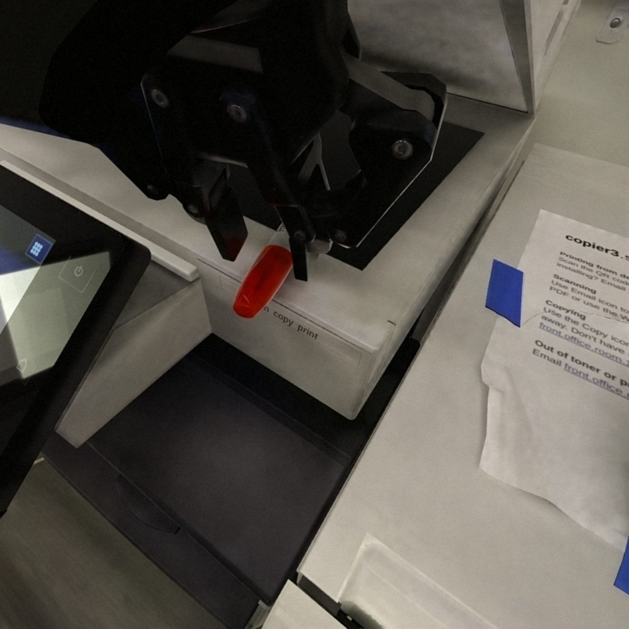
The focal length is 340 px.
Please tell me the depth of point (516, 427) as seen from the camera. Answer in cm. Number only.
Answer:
17.8
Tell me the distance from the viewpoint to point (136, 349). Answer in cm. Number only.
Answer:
23.1
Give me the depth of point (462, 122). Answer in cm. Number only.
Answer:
43.4
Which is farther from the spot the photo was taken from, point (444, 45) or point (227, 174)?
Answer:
point (444, 45)
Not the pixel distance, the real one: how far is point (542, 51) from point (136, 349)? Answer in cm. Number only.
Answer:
34.4
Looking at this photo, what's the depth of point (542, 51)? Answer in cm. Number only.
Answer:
23.6
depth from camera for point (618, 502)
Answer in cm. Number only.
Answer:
15.9
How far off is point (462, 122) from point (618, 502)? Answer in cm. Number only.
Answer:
43.1
